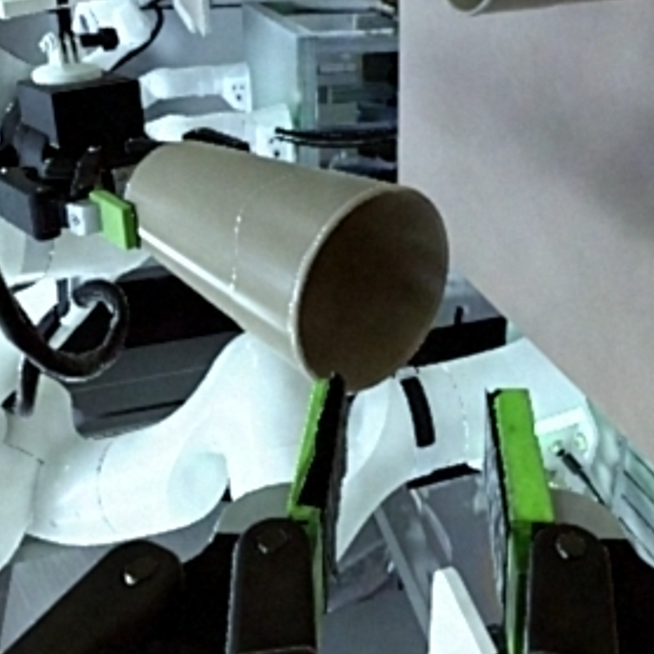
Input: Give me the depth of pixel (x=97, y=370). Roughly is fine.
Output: 56 centimeters.
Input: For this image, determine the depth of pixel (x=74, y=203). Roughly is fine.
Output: 39 centimeters.
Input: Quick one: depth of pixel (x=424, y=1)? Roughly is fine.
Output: 75 centimeters.
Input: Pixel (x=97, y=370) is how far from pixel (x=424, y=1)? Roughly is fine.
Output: 51 centimeters.
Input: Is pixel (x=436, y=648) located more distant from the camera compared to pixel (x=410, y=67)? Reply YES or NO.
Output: YES.
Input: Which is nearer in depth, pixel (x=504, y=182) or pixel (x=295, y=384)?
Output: Pixel (x=504, y=182).
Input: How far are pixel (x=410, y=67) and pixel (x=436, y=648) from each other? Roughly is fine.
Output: 84 centimeters.
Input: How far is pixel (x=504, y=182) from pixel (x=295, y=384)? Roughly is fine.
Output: 31 centimeters.
